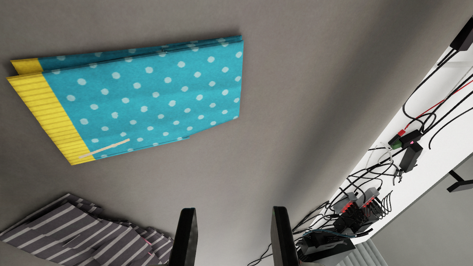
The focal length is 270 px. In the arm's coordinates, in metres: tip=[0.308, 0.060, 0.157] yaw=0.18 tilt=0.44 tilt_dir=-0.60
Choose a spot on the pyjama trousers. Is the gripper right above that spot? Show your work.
Pyjama trousers: pixel (82, 121)
Going straight down, the gripper lands at: (162, 12)
Offset right in the image ≈ -0.120 m
Offset up in the image ≈ -0.107 m
Image right, in the arm's axes = (cos(yaw), sin(yaw)) = (cos(0.18), sin(0.18)) = (0.984, 0.179)
Image up, in the arm's axes = (-sin(yaw), cos(yaw)) = (-0.179, 0.984)
Move = offset right * image right + offset up * image up = -0.120 * (0.984, 0.179) + (-0.107) * (-0.179, 0.984) = (-0.099, -0.127) m
Target = tip + move = (0.308, 0.060) + (-0.099, -0.127) = (0.209, -0.067) m
Length of the move = sqrt((-0.099)^2 + (-0.127)^2) = 0.161 m
Lined up (within 0.02 m)? 0.161 >= 0.02, so no
